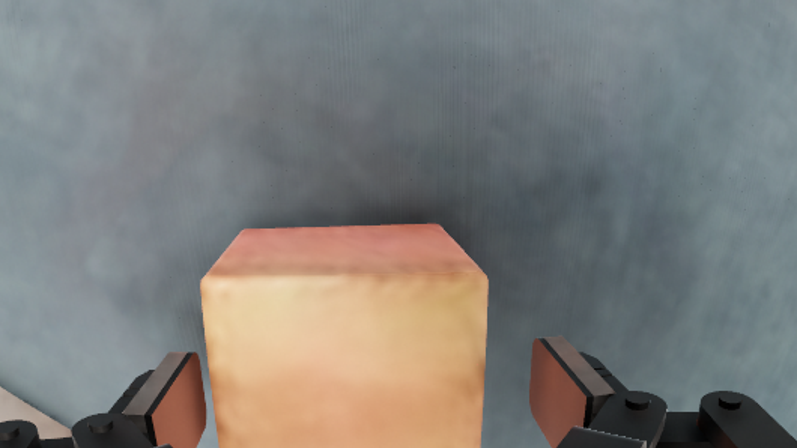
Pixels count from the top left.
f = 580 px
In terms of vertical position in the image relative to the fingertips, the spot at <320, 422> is further down.
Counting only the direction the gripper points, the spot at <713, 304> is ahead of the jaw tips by 6.0cm.
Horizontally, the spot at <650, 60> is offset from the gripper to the right.
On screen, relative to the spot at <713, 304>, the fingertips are lower.
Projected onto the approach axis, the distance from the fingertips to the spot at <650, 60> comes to 5.9cm.
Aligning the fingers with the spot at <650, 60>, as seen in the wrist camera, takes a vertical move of 9.1cm up.
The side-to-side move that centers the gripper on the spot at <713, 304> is 14.7cm right.
